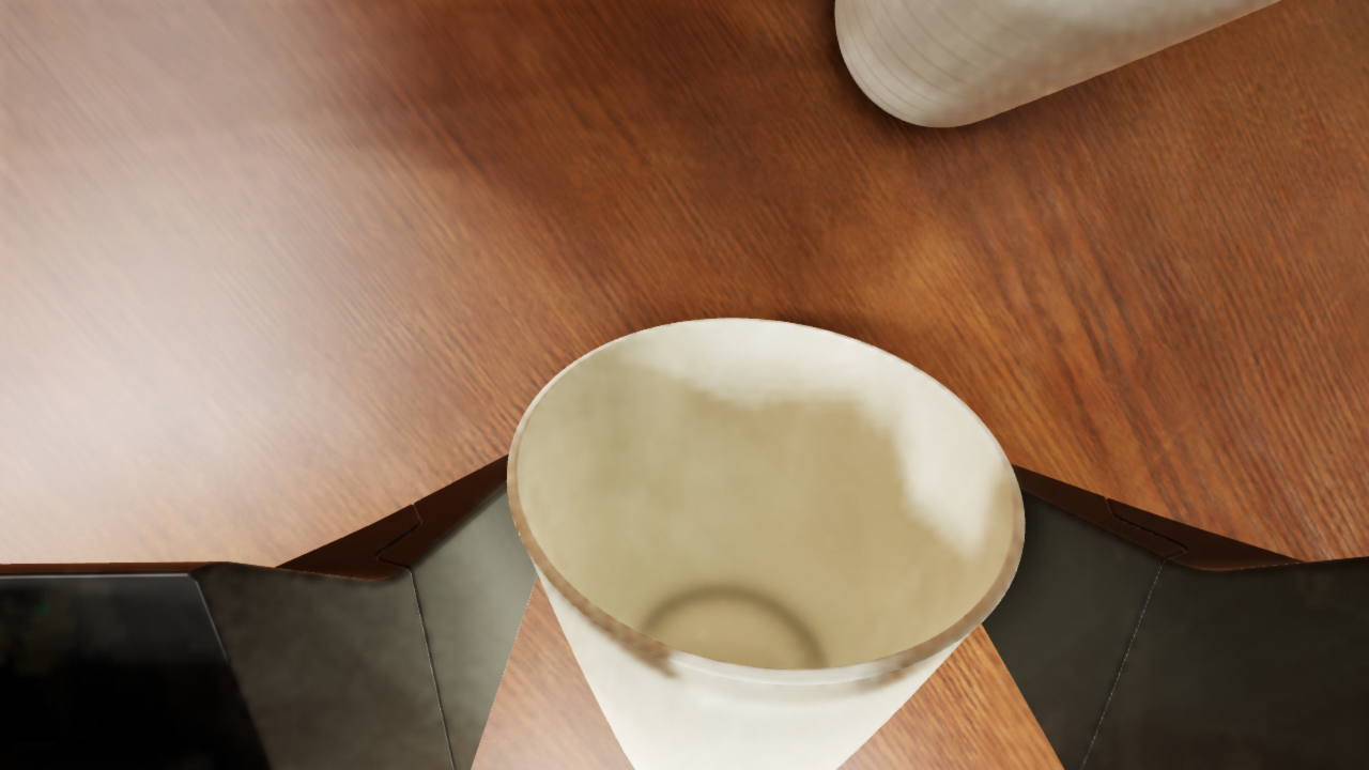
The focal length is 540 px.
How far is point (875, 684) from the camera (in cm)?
5.8
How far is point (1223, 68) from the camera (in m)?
0.144
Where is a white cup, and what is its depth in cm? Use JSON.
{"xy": [770, 566], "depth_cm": 14.6}
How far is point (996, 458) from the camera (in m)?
0.082
